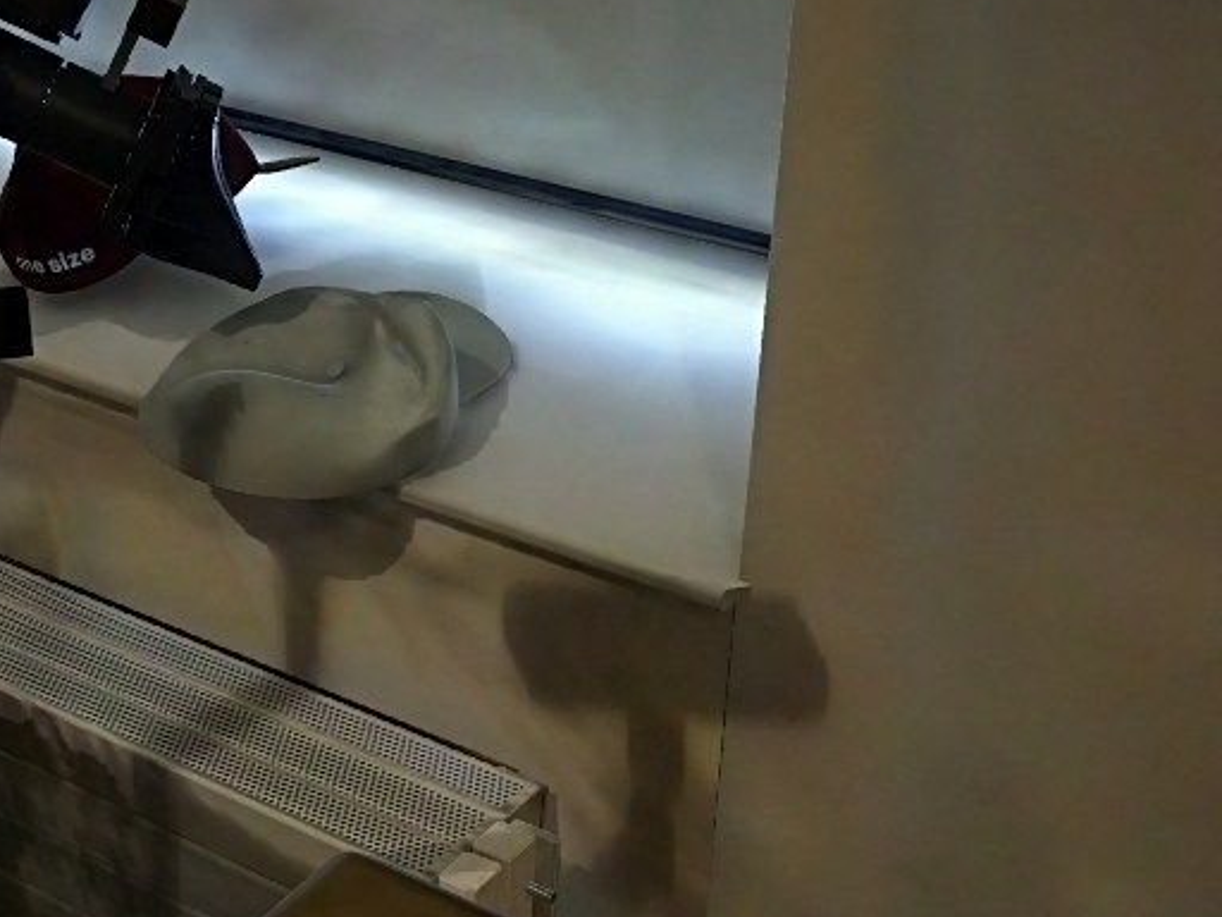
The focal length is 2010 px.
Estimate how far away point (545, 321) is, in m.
1.378
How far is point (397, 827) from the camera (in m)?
1.141
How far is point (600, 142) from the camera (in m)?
1.460
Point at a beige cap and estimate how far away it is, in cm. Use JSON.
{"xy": [275, 428], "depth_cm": 113.1}
